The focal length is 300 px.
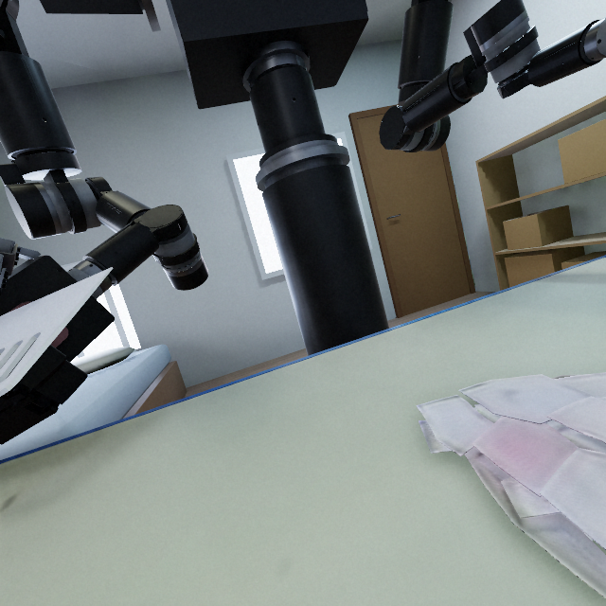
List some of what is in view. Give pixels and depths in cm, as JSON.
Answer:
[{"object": "white slotted panel", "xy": [34, 315], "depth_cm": 21.6}, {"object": "pile overlapping scraps", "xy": [546, 496], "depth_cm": 7.0}]

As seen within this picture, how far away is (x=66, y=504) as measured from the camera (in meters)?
0.136

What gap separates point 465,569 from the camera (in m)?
0.068

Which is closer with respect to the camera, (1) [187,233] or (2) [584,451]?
(2) [584,451]

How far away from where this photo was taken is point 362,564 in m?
0.075

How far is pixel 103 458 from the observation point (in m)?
0.170

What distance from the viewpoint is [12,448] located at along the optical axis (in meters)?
1.073

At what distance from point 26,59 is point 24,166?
0.577 feet

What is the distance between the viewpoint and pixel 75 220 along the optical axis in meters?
0.583

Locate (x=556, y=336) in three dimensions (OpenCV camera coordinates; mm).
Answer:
(139, 18, 166)

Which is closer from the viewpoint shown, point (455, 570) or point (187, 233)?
point (455, 570)

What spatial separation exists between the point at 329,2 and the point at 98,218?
0.564 m

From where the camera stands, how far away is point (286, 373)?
22.5cm

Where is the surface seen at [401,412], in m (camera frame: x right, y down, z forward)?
(0.044, 0.049, 0.135)

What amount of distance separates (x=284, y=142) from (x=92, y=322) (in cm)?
38.2

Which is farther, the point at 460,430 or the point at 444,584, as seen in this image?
the point at 460,430

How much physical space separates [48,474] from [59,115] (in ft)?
2.197

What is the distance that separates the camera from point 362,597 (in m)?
0.068
